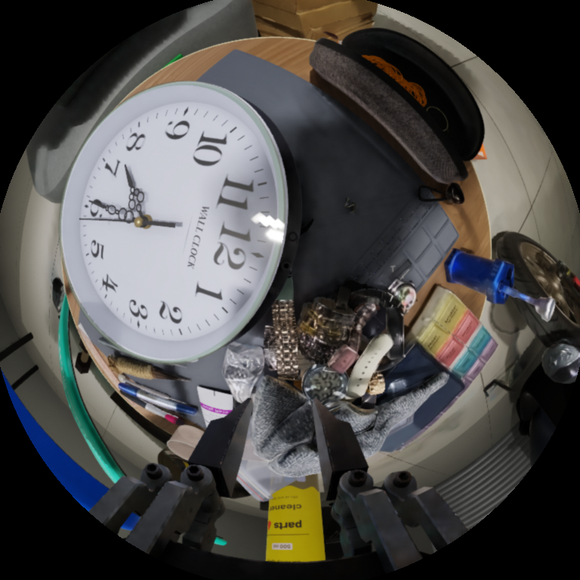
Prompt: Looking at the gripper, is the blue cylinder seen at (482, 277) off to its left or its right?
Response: right

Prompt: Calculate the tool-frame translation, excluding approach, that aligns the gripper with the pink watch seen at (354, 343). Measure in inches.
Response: 2.2 inches to the right, then 0.8 inches up

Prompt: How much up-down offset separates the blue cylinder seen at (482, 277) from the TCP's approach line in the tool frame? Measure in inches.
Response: 2.9 inches up

